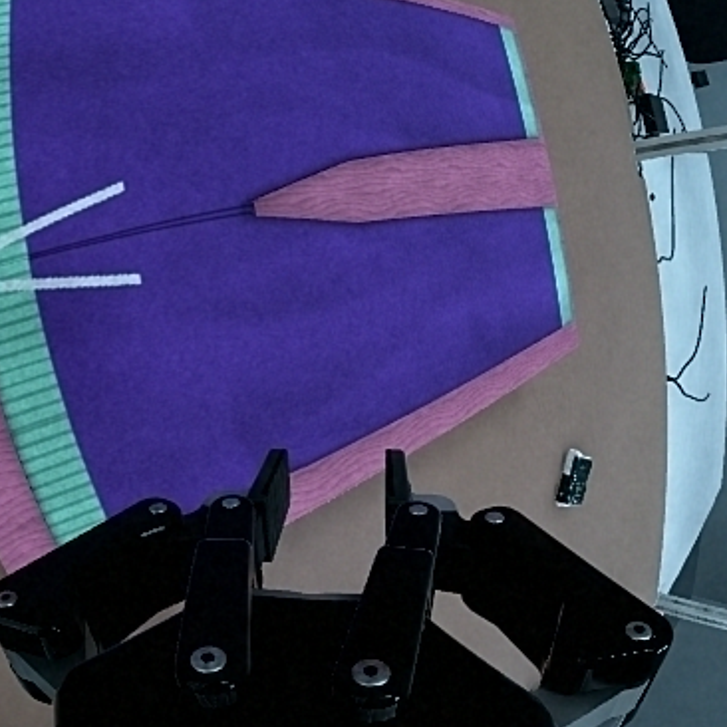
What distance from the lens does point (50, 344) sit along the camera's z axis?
0.199m

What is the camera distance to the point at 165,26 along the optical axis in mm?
210

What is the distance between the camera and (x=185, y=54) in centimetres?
22.0

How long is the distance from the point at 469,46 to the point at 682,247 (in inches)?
35.79

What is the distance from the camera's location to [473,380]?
1.256 feet

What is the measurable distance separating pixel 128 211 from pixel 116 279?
0.113ft

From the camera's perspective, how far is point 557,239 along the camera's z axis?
0.440 m

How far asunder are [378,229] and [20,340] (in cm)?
22.3

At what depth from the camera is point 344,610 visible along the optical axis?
0.279 ft

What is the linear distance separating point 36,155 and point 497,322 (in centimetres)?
34.6

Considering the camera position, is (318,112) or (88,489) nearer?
(88,489)

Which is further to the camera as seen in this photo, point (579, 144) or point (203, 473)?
point (579, 144)

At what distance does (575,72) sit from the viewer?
618 millimetres

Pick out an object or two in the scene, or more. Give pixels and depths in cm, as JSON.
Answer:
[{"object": "jogging trousers", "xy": [126, 344], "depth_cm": 22.2}, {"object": "board", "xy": [16, 525], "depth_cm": 19.3}]

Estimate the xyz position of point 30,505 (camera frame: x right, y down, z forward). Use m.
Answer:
(-0.168, 0.072, 0.198)

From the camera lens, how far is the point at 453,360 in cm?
36.1

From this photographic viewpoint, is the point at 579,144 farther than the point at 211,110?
Yes

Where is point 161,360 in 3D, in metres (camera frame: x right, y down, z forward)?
(-0.103, -0.001, 0.234)
